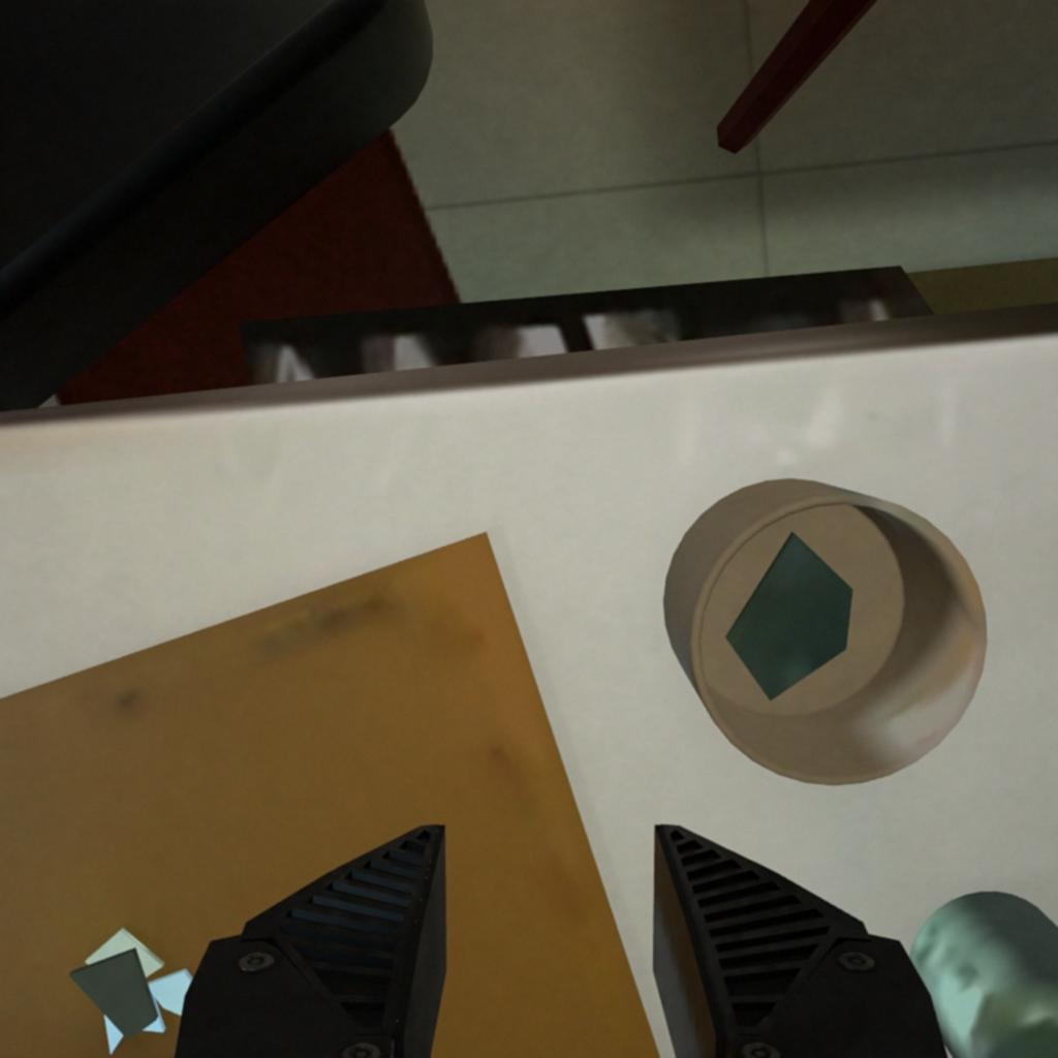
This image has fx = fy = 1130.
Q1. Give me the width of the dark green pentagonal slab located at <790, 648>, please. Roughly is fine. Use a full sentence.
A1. In reality, the dark green pentagonal slab located at <790, 648> is 3 centimetres wide.

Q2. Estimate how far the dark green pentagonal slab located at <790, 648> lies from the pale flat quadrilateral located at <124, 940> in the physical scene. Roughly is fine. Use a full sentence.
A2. The real-world distance between the pale flat quadrilateral located at <124, 940> and the dark green pentagonal slab located at <790, 648> is approximately 17 centimetres.

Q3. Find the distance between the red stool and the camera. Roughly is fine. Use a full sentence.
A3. The red stool has a depth from the camera of 78 centimetres.

